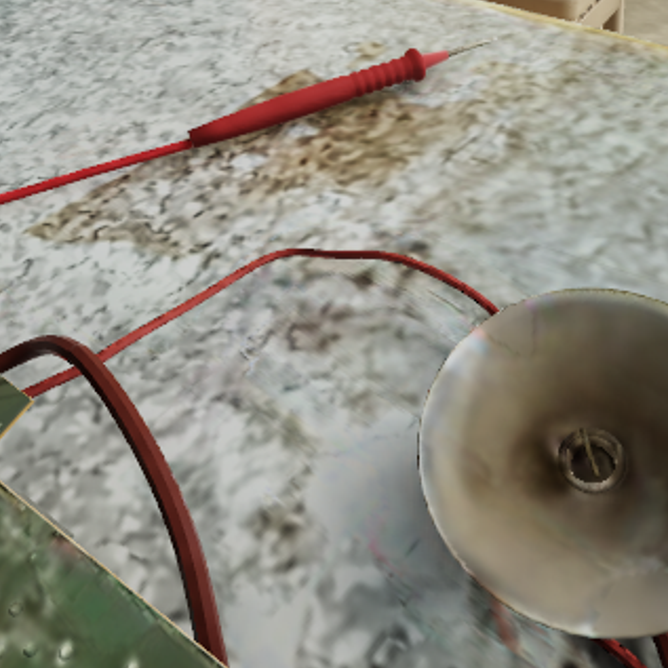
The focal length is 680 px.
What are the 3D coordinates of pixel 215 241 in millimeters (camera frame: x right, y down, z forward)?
(-35, -30, 205)

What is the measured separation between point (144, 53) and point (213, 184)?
112 millimetres

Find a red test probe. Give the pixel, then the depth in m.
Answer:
(420,64), 0.243 m

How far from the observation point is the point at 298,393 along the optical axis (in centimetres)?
16.6

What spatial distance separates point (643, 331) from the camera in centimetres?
12.3

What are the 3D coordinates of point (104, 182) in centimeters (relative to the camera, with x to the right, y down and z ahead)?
(-7.8, -5.4, 23.1)

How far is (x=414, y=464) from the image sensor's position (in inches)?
5.91

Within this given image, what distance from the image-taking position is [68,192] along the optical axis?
22.9 cm

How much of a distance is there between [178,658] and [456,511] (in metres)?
0.058

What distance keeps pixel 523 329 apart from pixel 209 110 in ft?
0.570

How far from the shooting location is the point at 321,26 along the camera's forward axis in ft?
0.967

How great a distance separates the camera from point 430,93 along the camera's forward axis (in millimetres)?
247

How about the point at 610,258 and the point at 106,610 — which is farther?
the point at 610,258

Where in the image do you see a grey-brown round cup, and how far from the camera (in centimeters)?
(629, 447), 12.5 centimeters

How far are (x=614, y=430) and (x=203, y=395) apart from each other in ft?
0.307

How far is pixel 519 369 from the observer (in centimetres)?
13.3

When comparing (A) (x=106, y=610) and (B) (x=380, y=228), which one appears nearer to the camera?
(A) (x=106, y=610)

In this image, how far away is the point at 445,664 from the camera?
12.6cm
